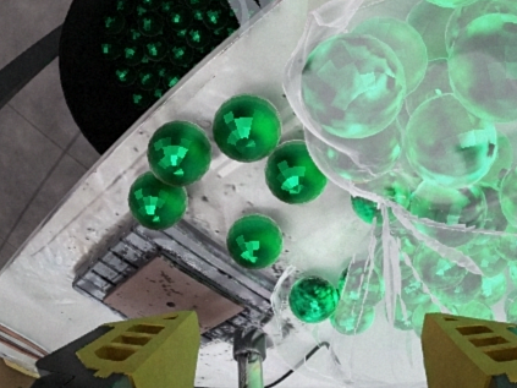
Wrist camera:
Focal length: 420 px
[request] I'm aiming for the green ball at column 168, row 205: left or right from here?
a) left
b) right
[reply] a)
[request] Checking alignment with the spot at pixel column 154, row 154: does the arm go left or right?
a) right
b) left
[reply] b)
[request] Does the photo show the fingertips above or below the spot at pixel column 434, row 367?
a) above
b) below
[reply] a)
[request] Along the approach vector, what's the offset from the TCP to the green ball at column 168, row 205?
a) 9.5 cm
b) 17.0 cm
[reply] b)
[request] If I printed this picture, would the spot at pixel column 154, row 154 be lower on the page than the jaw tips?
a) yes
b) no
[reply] b)
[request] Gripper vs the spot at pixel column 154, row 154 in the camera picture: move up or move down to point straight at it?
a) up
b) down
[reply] a)
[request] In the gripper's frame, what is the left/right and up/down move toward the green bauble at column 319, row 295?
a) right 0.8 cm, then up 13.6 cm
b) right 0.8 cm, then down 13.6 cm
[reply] b)
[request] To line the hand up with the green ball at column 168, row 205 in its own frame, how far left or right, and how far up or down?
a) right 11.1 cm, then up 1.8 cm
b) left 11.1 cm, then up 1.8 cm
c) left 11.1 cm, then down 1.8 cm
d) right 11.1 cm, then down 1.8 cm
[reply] c)
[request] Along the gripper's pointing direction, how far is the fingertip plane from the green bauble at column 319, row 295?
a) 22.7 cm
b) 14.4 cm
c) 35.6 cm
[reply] a)
